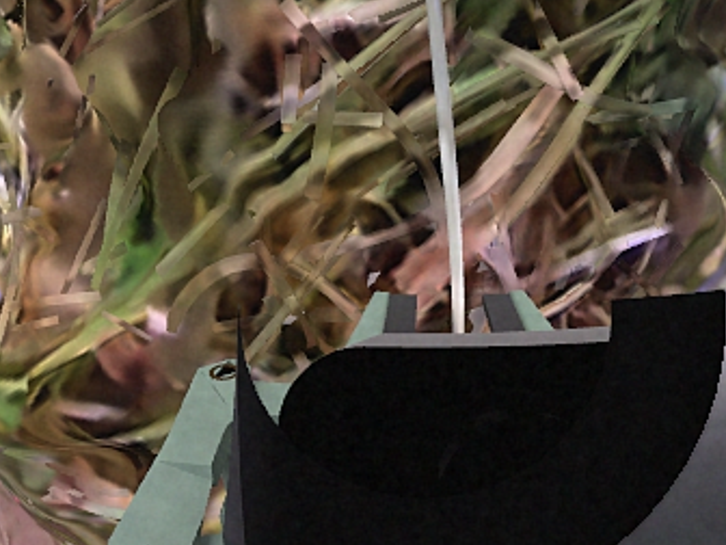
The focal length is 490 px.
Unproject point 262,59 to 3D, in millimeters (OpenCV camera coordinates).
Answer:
(-30, -60, 128)

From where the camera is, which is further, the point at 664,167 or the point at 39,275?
the point at 664,167

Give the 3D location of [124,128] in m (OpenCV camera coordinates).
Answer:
(-0.082, -0.044, 0.145)

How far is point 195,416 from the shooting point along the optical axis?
73 millimetres

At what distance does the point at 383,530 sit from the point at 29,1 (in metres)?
0.215

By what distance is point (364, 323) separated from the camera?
0.386 feet

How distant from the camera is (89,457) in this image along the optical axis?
7.04 inches

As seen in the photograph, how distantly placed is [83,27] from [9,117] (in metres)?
0.048

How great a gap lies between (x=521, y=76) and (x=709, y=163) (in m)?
0.136

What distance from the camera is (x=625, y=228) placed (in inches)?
7.57

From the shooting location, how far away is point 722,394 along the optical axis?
0.013 m

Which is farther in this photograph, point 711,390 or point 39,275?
point 39,275

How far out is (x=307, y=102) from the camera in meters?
0.131

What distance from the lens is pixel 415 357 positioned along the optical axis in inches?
1.27

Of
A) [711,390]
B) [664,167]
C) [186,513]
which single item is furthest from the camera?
[664,167]

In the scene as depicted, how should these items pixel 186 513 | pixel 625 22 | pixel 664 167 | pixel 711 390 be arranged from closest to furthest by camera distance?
pixel 711 390, pixel 186 513, pixel 625 22, pixel 664 167

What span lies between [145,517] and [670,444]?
0.059m

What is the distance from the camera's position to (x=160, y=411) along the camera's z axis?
0.154 meters

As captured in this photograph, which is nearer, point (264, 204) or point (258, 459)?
point (258, 459)

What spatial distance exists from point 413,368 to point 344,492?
16 mm

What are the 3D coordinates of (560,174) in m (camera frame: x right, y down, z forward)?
(0.073, -0.035, 0.167)

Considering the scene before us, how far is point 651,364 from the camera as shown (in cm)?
1.5

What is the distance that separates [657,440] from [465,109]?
0.145 m
